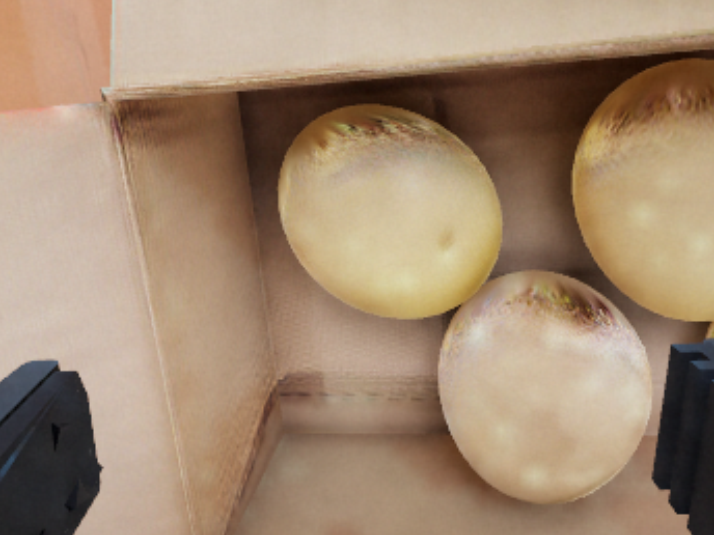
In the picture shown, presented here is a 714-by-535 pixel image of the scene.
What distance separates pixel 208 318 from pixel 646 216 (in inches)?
3.90

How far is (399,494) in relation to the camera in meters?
0.173

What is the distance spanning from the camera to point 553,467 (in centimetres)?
14.7

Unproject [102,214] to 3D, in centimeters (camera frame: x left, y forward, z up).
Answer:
(4.7, 12.1, 0.9)

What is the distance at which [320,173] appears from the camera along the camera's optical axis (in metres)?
0.147

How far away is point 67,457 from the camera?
6.3 centimetres

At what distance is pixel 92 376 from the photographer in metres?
0.125

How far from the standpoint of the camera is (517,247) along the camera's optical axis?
18.1 centimetres

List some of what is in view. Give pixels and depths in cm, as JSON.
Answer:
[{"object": "round yellowish produce", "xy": [559, 432], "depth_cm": 14.6}]

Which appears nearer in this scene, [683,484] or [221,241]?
[683,484]

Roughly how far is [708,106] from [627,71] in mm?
37

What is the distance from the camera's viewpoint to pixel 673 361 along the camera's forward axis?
6.5 centimetres

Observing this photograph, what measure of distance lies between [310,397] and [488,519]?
69 mm

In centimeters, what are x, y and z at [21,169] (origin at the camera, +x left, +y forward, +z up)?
(5.7, 11.3, 1.7)

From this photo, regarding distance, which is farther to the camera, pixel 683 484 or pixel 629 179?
pixel 629 179

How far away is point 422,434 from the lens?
0.202 meters

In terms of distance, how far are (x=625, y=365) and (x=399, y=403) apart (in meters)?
0.072

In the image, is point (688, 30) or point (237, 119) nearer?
point (688, 30)
